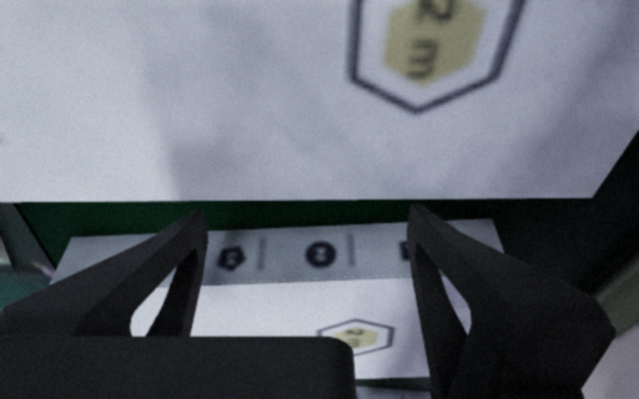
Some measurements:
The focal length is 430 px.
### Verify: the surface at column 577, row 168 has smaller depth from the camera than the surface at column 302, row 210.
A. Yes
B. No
A

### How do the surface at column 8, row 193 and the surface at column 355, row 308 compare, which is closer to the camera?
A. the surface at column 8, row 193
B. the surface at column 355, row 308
A

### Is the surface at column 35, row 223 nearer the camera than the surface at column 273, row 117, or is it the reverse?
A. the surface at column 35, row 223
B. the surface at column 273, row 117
B

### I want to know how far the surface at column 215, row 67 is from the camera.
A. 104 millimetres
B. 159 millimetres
A

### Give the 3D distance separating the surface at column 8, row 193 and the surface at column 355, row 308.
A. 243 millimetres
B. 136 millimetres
B

